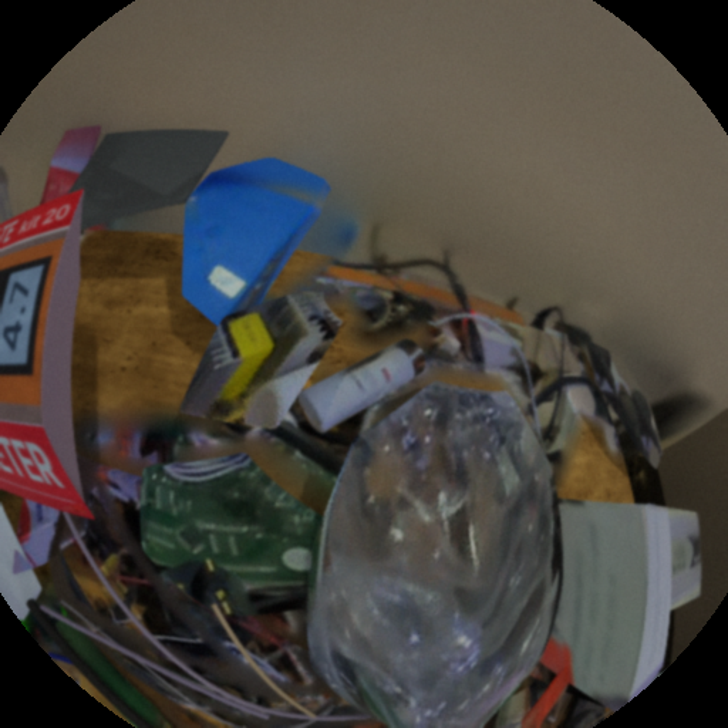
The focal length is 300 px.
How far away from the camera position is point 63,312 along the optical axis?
0.224 feet

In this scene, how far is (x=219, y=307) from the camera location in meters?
0.150

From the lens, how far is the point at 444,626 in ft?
0.240

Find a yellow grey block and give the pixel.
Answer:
[279, 343]

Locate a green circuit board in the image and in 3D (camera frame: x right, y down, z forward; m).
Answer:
[219,539], at (-0.064, 0.078, 0.105)

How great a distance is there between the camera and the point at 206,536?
10.4 cm

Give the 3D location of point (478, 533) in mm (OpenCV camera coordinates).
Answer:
(48, 71, 103)

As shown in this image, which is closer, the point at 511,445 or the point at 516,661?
the point at 516,661

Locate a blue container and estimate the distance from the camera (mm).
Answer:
(270, 219), 155 mm

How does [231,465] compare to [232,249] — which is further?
[232,249]

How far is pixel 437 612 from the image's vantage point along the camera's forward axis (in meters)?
0.078

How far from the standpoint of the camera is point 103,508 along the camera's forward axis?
10.1cm

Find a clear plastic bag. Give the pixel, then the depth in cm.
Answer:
[393,546], 10.3 cm

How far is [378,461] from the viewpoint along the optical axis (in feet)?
0.452

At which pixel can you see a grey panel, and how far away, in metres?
(151, 167), 0.142 metres

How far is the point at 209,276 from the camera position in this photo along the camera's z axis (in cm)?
15.1

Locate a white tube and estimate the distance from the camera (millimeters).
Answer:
(388, 370), 183 millimeters

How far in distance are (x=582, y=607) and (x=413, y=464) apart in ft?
0.473

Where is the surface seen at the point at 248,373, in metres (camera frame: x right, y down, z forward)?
(-0.054, 0.004, 0.131)

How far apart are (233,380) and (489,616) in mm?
148

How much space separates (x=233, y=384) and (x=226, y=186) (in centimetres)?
13.3

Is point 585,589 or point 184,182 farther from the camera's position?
point 184,182

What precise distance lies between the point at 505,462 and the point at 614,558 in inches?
3.64
